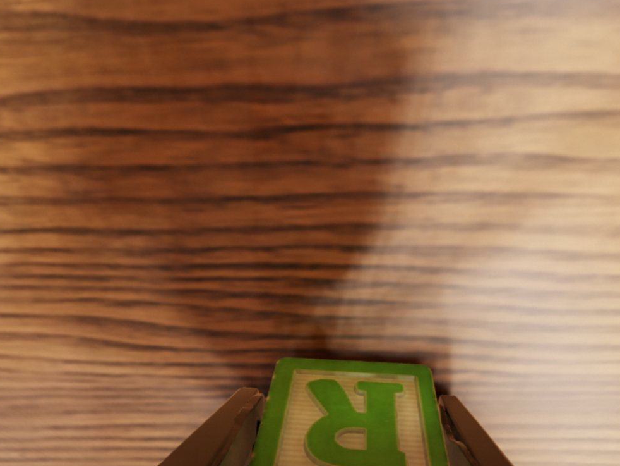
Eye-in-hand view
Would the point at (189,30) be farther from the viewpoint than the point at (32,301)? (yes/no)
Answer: No.
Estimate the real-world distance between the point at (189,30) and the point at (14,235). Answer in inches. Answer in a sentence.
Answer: Between the point at (189,30) and the point at (14,235), the distance is 2 inches.
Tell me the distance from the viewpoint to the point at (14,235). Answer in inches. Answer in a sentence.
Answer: The point at (14,235) has a depth from the camera of 3 inches.
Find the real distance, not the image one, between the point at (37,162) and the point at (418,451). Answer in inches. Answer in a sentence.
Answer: From the point at (37,162) to the point at (418,451) it is 3 inches.
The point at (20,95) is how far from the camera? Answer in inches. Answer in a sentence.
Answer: The depth of the point at (20,95) is 3 inches.
